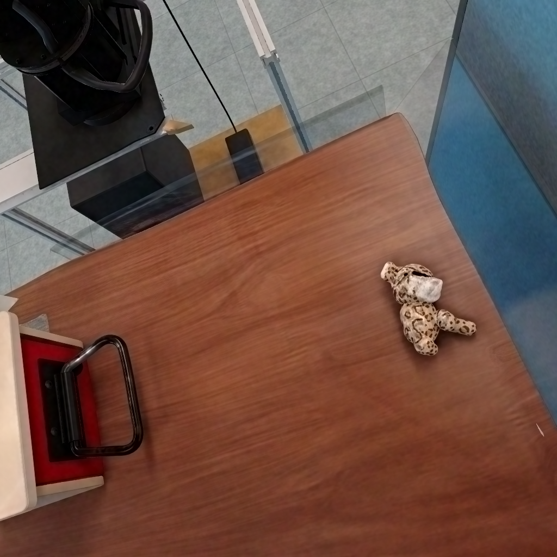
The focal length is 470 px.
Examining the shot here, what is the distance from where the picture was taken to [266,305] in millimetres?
424

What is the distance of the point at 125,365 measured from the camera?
403mm

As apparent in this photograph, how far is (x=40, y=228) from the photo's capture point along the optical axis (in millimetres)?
812

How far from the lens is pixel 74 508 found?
1.377 feet

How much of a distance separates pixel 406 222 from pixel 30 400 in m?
0.340

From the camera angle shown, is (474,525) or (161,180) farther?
(161,180)

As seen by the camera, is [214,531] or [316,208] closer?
[214,531]

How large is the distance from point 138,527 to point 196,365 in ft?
0.465

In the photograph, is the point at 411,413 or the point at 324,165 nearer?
the point at 411,413

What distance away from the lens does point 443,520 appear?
1.112ft

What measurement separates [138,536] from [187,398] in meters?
0.118

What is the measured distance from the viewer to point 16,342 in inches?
14.50

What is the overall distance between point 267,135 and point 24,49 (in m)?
0.742

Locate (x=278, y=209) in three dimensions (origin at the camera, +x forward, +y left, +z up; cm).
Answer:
(44.9, 0.0, 6.6)

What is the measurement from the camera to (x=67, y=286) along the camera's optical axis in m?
0.492

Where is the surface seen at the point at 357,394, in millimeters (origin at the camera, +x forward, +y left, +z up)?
(380, -64, -93)

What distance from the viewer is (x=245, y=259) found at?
1.453 feet
